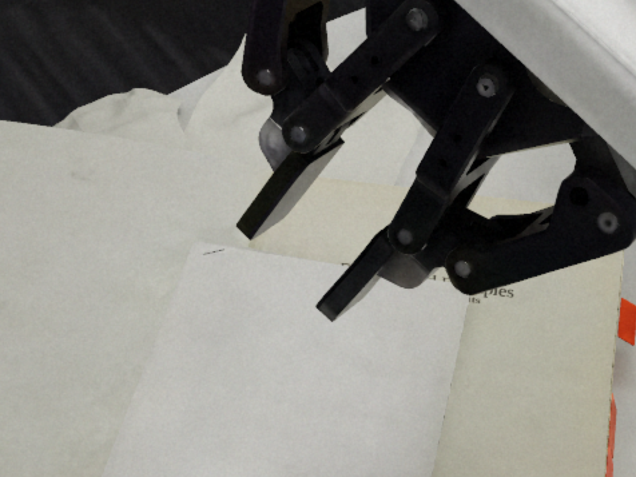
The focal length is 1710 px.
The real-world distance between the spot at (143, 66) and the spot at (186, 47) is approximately 0.07 m.
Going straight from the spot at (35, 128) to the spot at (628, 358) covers 0.33 m.
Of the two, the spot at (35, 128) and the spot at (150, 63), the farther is the spot at (150, 63).
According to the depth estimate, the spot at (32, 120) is 2.12 m from the camera.
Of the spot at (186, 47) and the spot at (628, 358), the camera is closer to the spot at (628, 358).
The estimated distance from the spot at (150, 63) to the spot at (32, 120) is 0.18 m.
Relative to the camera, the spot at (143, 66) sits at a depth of 2.21 m.
